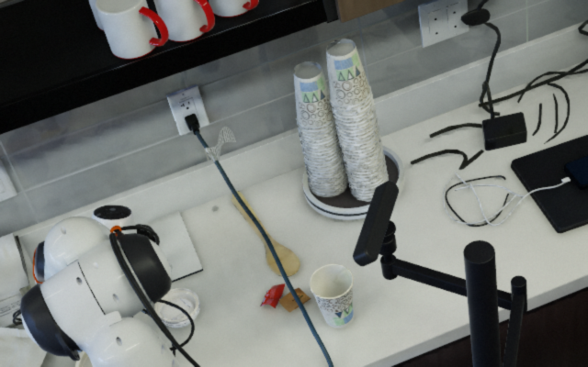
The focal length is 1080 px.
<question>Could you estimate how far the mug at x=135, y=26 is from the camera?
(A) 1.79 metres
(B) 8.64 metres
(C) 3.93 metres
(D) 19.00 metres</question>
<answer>A</answer>
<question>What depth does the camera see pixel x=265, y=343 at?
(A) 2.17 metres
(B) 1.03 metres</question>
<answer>A</answer>
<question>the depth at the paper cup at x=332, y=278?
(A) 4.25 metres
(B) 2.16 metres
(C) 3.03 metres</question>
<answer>B</answer>
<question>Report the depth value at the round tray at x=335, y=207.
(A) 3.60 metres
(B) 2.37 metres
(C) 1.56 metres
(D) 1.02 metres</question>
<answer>B</answer>
